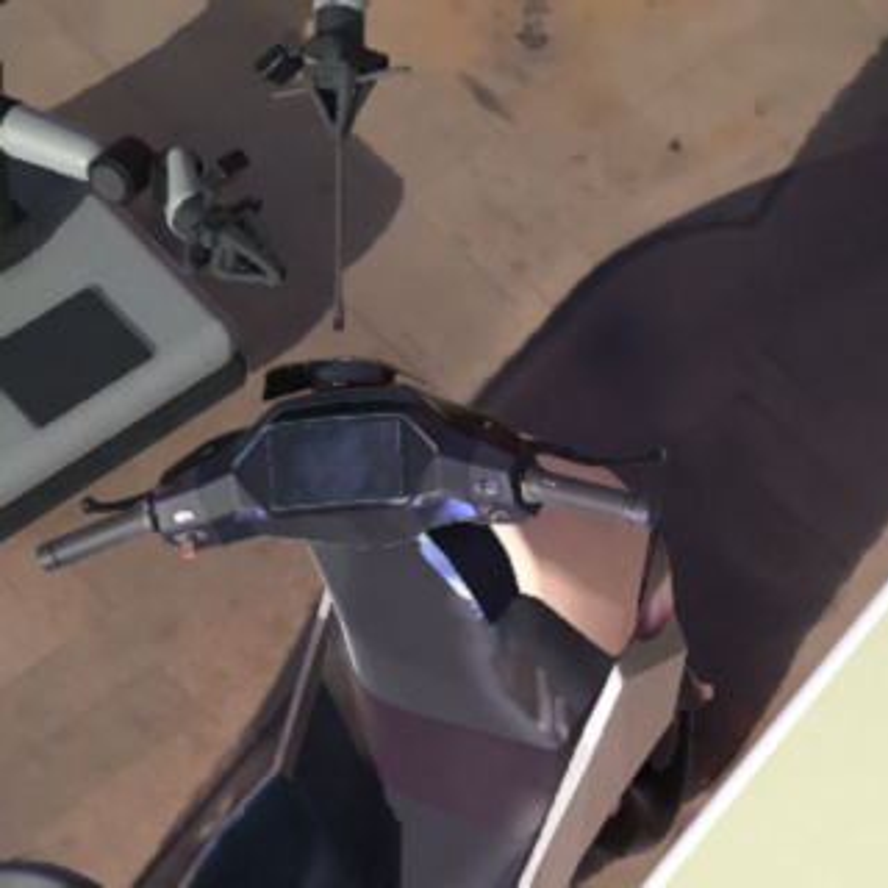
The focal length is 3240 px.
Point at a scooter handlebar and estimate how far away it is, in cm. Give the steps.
Pixel: (334, 442)
Edge pixels: (342, 388), (354, 546)
Apparent size = √((354 - 342)² + (546 - 388)²) = 158 px
Physical size ≈ 17.7 cm
Distance from the camera = focal length · physical size / apparent size = 3240 · 17.7 / 158 = 363.0 cm
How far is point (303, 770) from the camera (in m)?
4.054
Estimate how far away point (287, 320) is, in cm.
483.1
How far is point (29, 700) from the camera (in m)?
4.428
